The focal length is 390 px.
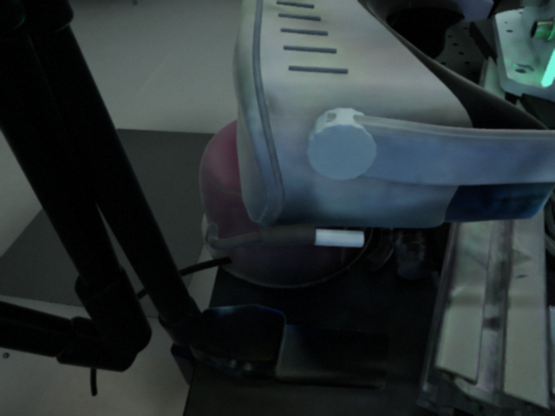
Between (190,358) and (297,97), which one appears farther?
(190,358)

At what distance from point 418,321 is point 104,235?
0.559 ft

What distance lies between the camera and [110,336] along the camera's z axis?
17.5cm

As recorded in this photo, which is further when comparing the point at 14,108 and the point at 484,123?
the point at 484,123

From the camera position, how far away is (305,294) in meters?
0.236

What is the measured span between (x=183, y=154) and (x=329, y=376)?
4.776 feet

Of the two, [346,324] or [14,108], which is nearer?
[14,108]

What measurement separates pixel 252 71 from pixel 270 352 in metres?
0.131

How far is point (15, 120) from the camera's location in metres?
0.100

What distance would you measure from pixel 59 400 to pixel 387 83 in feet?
3.426

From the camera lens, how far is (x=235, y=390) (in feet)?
0.646

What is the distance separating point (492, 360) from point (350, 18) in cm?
15.0

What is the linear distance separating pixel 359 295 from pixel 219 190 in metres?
0.104

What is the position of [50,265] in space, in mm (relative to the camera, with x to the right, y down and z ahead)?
(-685, 174, 1176)

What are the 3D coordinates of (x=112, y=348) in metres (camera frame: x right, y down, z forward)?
(-0.078, 0.066, 0.183)

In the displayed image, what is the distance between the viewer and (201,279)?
1115 millimetres

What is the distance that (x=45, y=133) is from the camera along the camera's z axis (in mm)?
106

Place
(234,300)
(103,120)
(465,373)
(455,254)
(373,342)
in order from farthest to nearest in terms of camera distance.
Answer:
(234,300)
(373,342)
(455,254)
(465,373)
(103,120)

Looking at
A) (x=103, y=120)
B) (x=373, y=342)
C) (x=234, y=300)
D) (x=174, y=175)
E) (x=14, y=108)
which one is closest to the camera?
(x=14, y=108)

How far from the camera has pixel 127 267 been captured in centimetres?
115.5

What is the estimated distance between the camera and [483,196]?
0.449 ft

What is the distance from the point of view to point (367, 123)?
0.120 metres

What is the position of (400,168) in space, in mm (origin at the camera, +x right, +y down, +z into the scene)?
(40, -13, 127)
